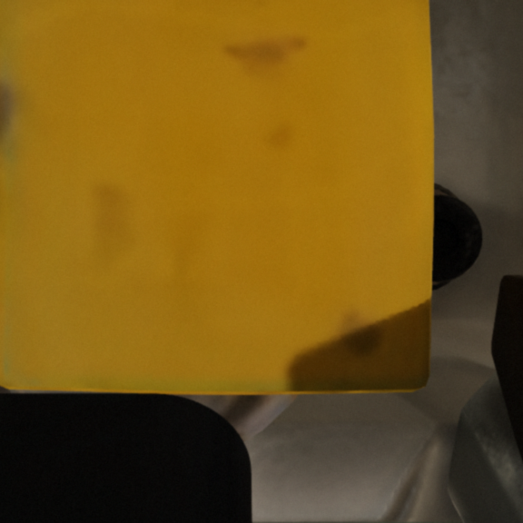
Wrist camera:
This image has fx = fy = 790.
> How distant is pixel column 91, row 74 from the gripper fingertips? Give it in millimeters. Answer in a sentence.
Measured from the fingertips, pixel column 91, row 74 is 43 mm away.
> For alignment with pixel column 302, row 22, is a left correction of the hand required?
no
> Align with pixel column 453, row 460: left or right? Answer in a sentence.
Relative to the end effector, pixel column 453, row 460 falls on the right.
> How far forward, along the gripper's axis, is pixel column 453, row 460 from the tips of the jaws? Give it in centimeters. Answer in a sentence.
Along the gripper's pointing direction, pixel column 453, row 460 lies ahead of the fingertips by 11.3 cm.
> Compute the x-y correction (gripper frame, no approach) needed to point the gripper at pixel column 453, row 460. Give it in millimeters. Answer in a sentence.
To center pixel column 453, row 460 on the tool axis, the gripper moves 78 mm to the right and 120 mm down.
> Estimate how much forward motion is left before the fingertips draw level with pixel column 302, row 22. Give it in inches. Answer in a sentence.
The gripper's remaining advance to be level with pixel column 302, row 22 is 0.6 in.
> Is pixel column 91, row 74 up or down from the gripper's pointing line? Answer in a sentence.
In gripper coordinates, pointing straight at pixel column 91, row 74 requires the gripper to move up.
